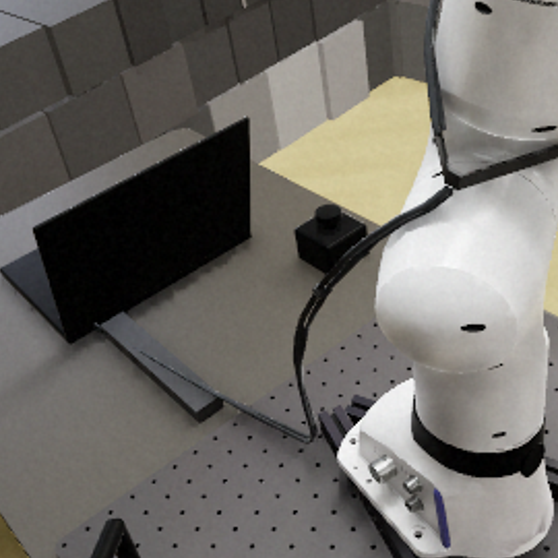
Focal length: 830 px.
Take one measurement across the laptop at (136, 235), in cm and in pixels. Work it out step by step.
Physical span ≈ 40.1 cm
Endpoints: (27, 300), (249, 168)
Span in pixels = √((249 − 27)² + (300 − 168)²) = 258 px
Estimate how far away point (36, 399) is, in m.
1.120
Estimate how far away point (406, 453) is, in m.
0.766
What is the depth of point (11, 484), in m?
1.010
